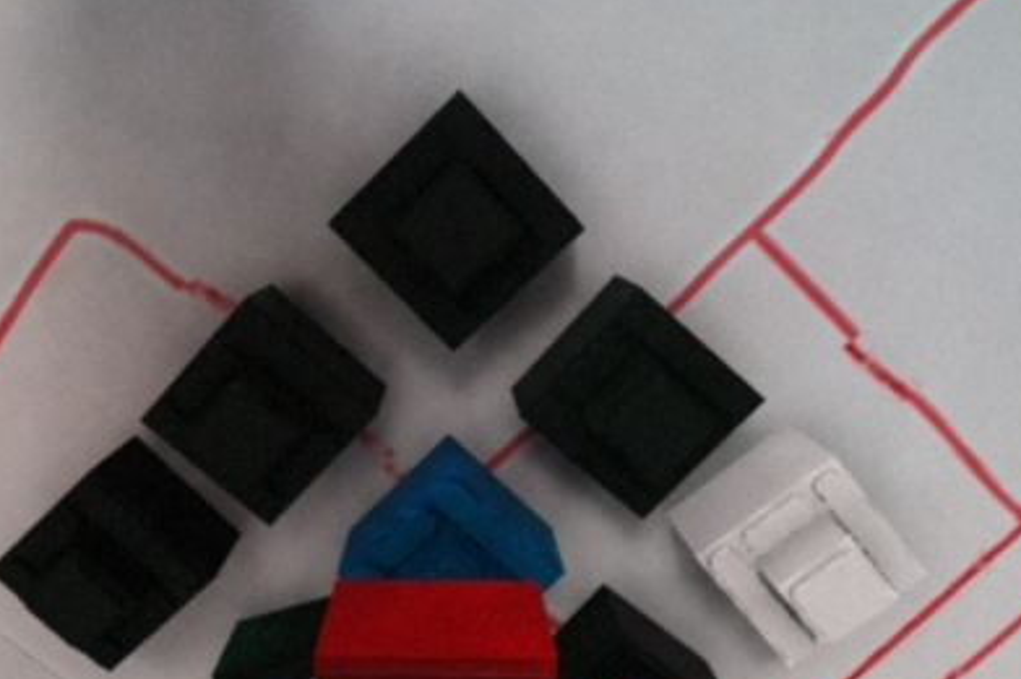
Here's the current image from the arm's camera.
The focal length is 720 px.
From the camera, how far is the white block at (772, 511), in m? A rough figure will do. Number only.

0.13

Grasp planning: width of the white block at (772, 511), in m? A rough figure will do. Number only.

0.03

